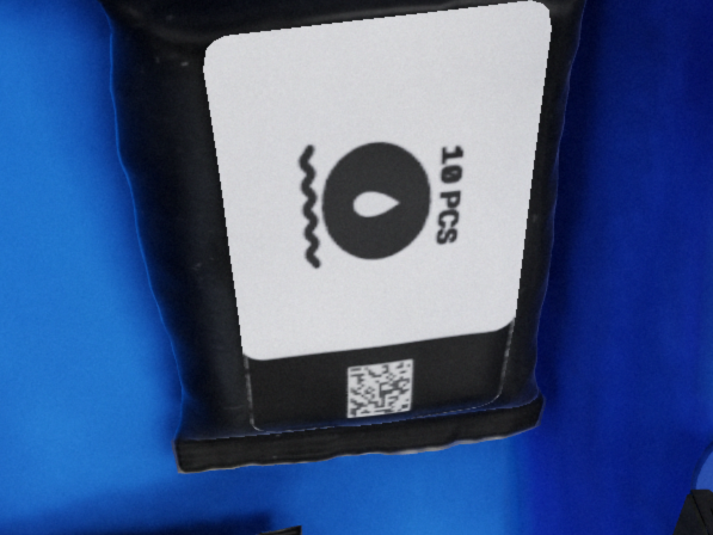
Q1. Can you measure the surface at <241, 412> to the surface at <380, 245>?
A. 4.0 inches
B. 1.9 inches
C. 8.2 inches
A1. B.

Q2. Give me the range from the camera to the surface at <38, 49>.
A. 3.6 inches
B. 6.5 inches
C. 1.2 inches
D. 2.1 inches
A2. B.

Q3. For this image, determine the depth of the surface at <665, 272>.
A. 6.3 inches
B. 20.0 inches
C. 11.3 inches
A3. A.

Q4. Is the surface at <164, 4> or the surface at <45, 87> the nearer one?
A. the surface at <45, 87>
B. the surface at <164, 4>
A4. B.

Q5. Range to the surface at <241, 412>?
A. 12.3 inches
B. 6.9 inches
A5. B.

Q6. How far is the surface at <380, 245> from where the picture was taken?
A. 1.5 inches
B. 3.0 inches
C. 0.8 inches
D. 6.0 inches
A6. D.

